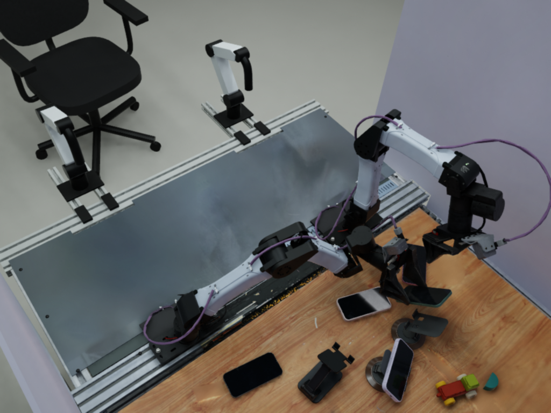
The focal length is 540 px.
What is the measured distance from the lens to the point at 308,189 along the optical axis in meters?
1.810

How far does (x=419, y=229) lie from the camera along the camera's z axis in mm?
1731

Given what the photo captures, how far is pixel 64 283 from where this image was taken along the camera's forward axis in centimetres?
153.1

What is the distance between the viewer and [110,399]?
1343 mm

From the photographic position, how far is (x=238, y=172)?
6.040ft

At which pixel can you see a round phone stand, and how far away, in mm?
(375, 378), 1398 mm

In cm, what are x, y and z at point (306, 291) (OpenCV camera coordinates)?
(9.0, 24.6, 156.4)

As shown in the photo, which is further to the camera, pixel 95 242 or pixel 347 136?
pixel 347 136

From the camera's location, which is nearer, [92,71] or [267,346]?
[267,346]

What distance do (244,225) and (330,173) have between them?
1.226 feet

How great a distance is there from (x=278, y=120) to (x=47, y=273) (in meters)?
0.967

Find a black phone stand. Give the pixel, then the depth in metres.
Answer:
(315,387), 1.348 metres

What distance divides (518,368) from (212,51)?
137.2cm

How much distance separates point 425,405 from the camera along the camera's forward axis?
1.372 m

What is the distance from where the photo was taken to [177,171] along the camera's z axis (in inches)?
72.09

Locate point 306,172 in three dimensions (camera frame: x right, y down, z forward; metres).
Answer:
(0.107, -0.118, 1.860)

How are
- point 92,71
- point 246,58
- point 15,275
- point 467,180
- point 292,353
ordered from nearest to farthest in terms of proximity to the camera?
1. point 467,180
2. point 292,353
3. point 15,275
4. point 246,58
5. point 92,71

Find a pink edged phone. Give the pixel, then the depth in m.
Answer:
(356,302), 1.535 m

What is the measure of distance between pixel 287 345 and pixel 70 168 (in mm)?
857

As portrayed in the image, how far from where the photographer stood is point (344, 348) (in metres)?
1.458
